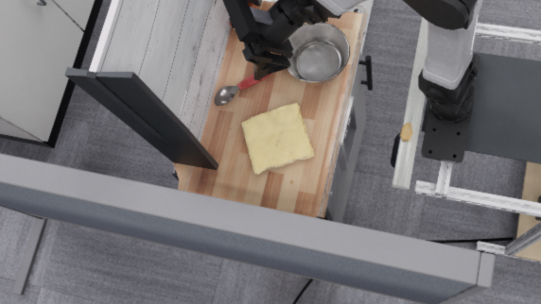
Relative to the camera, the spot at pixel (x=342, y=67) sits at a depth of 3.6ft.
In this image, the depth of the yellow napkin @ (x=276, y=145) is roughly 3.7ft.
From the camera's viewpoint, the closer of the spoon @ (x=227, y=91) and the spot at pixel (x=120, y=160) is the spoon @ (x=227, y=91).
Measured from the camera, the spot at pixel (x=9, y=296) is 5.8ft away.
